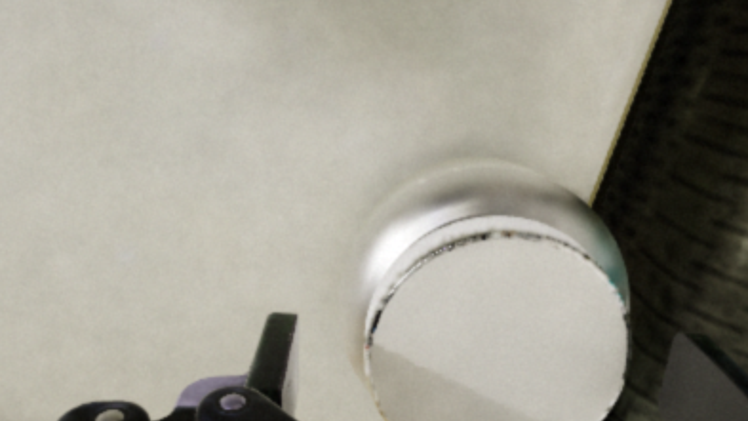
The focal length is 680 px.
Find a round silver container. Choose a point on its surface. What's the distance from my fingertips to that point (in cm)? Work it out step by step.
Where the fingertips would meet: at (476, 333), depth ≈ 17.3 cm
Round silver container: at (471, 334), depth ≈ 15.8 cm
Forward = object depth - fingertip depth = 15.8 - 17.3 = -1.5 cm
Right of the fingertips ≈ -0.3 cm
Down from the fingertips ≈ -0.1 cm
Straight-line distance = sqrt(forward^2 + right^2 + down^2) = sqrt((-1.5)^2 + (-0.3)^2 + (-0.1)^2) = 1.5 cm
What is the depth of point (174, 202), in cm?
21.3
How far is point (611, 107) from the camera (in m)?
0.201
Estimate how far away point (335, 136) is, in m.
0.205
